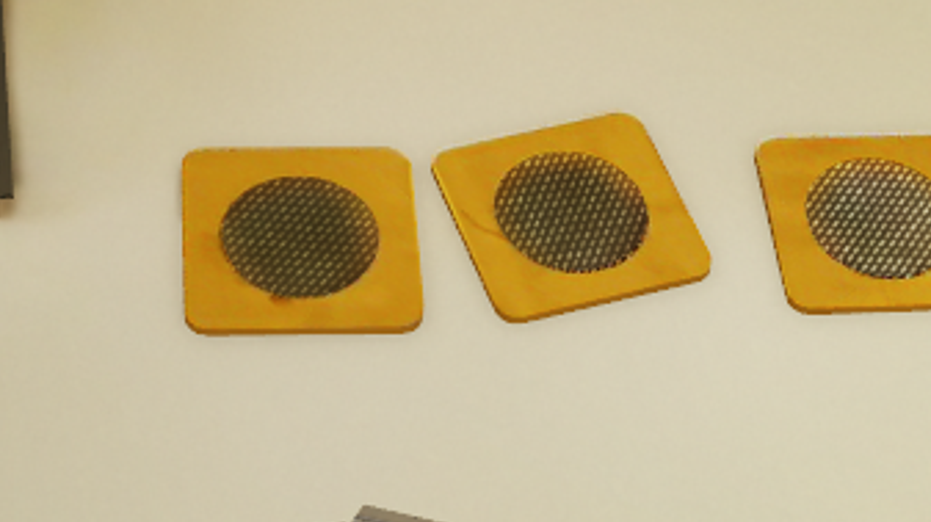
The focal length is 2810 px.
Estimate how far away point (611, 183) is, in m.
1.817
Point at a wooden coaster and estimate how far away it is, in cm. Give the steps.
Pixel: (346, 269)
Edge pixels: (183, 241), (419, 241)
Size in pixels = 419 - 183 = 236 px
Physical size: about 14.8 cm
Depth = focal length * physical size / size in pixels = 2810 * 14.8 / 236 = 176.2 cm
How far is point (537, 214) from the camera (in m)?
1.794
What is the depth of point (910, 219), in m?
1.827
